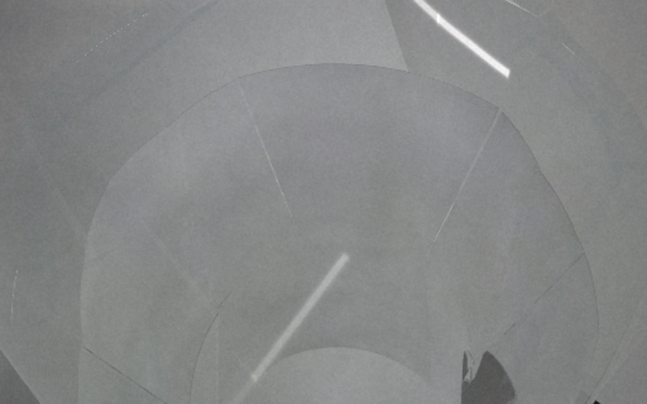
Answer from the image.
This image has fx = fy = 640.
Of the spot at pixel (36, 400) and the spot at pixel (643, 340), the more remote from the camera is the spot at pixel (643, 340).
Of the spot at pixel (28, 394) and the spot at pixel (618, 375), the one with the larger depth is the spot at pixel (618, 375).
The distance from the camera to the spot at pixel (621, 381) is 377mm.
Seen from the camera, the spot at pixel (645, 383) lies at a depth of 368mm.
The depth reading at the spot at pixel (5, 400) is 191mm.
